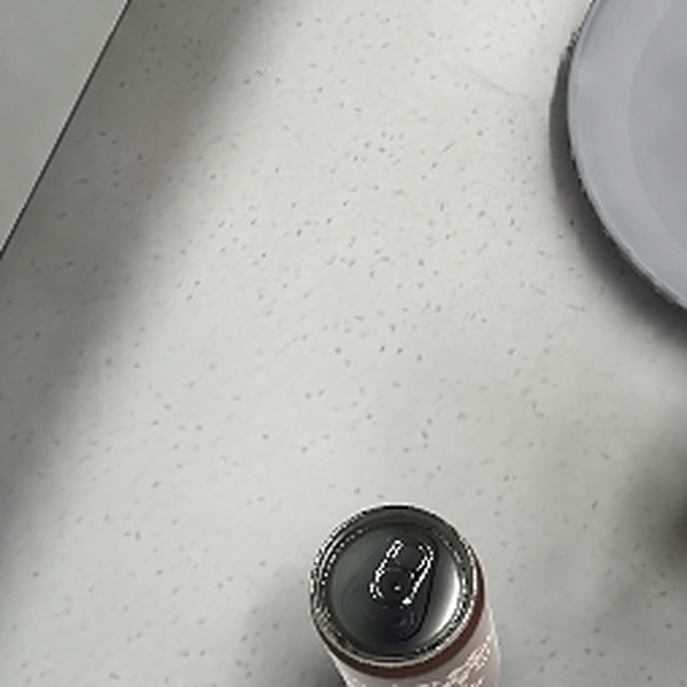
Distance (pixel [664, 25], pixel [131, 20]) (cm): 25.0
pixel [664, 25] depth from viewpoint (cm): 69.4
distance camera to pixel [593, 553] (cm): 58.9
